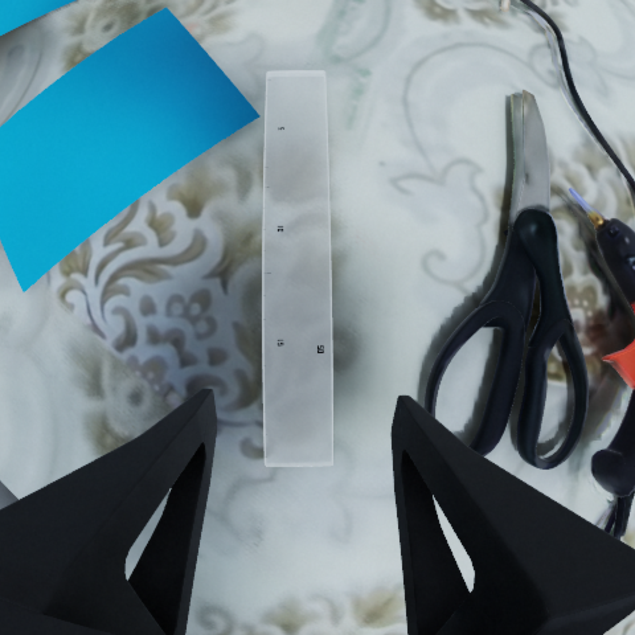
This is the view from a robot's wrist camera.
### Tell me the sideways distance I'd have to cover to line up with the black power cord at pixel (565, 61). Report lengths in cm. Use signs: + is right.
15.1

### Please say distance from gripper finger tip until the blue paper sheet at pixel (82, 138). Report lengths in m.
0.186

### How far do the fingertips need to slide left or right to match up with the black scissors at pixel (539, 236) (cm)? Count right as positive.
10.7

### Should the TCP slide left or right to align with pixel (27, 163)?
left

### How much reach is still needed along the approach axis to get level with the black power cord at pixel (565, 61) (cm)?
16.1

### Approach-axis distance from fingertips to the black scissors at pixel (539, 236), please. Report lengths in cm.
9.0

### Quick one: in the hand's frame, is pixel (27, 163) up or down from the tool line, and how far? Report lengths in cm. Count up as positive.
5.5

